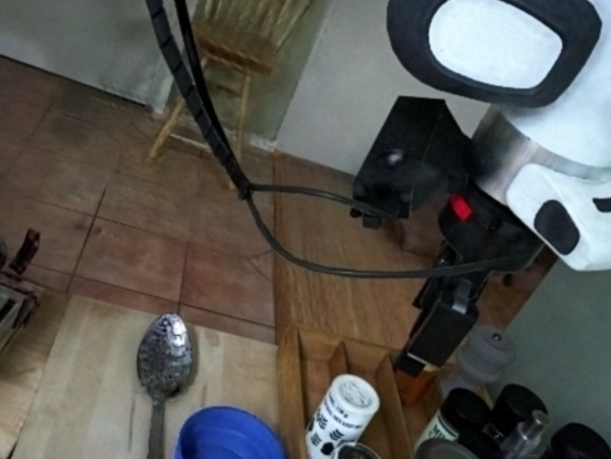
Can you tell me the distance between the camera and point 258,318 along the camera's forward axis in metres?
2.370

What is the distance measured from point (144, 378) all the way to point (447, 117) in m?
0.435

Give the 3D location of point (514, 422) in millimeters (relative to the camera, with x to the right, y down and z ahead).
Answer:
(214, 198, 707)

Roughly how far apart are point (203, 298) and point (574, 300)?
5.610 ft

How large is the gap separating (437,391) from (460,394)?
11.5 centimetres

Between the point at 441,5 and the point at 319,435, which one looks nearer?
the point at 441,5

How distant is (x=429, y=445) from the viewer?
1.729ft

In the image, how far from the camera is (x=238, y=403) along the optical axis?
0.758 meters

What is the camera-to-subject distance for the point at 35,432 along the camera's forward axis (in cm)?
62.7

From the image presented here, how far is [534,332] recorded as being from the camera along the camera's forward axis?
0.827 metres

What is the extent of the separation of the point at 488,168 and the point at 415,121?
0.240 ft

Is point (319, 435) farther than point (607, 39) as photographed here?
Yes

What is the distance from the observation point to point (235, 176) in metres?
0.387

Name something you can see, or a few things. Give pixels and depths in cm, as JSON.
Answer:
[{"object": "metal serving spoon", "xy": [159, 390], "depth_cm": 72.6}]

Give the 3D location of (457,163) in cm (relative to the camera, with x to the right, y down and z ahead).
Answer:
(10.3, -4.5, 46.0)

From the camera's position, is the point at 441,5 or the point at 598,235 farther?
the point at 598,235

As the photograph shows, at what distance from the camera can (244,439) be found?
693mm

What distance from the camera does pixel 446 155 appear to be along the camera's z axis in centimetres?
45.9
